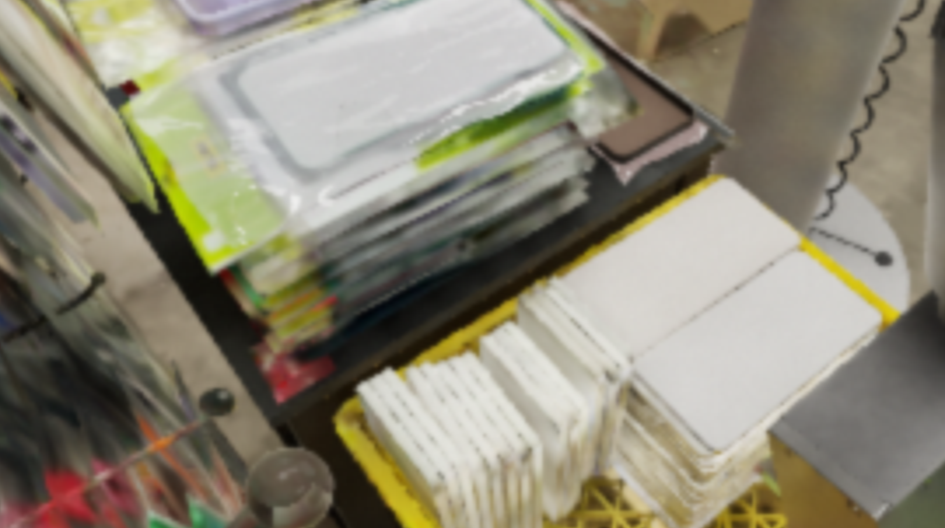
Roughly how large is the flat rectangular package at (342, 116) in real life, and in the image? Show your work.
True size ≈ 19.9 cm
Edges: (175, 174), (559, 42)
Size in the image = √((559 − 175)² + (174 − 42)²) = 406 px
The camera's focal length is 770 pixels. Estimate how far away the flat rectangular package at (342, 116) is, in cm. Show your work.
Depth = focal length × true size ÷ size in the image = 770 × 19.9 ÷ 406 = 37.7 cm
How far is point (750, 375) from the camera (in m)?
0.45
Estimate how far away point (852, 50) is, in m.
0.83
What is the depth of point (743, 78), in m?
0.93
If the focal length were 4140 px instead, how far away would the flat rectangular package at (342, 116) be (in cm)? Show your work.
Depth = focal length × true size ÷ size in the image = 4140 × 19.9 ÷ 406 = 202.9 cm
